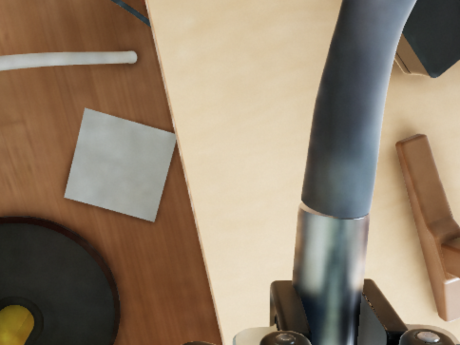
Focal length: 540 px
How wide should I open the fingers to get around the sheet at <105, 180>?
0.164 metres.
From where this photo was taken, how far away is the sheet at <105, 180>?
0.960 metres.
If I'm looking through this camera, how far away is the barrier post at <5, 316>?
0.890 metres.
